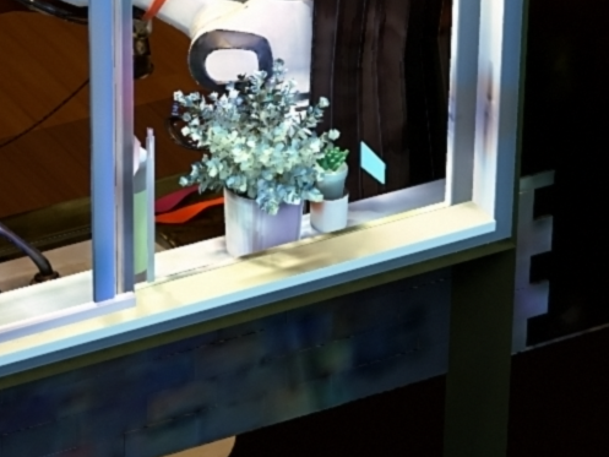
In camera coordinates, the potted plant at (x=277, y=175) has a depth of 4.52 metres.
Pixel (x=194, y=189) is at a depth of 5.25 metres.
Taking depth into account, pixel (x=321, y=181) and the potted plant at (x=277, y=175) are 0.09 metres apart.
Looking through the camera, pixel (x=331, y=183) is about 4.59 metres away.
The Euclidean distance from pixel (x=208, y=39) to pixel (x=194, y=189) measures 0.51 metres.
The camera sees pixel (x=208, y=39) at a depth of 4.77 metres.
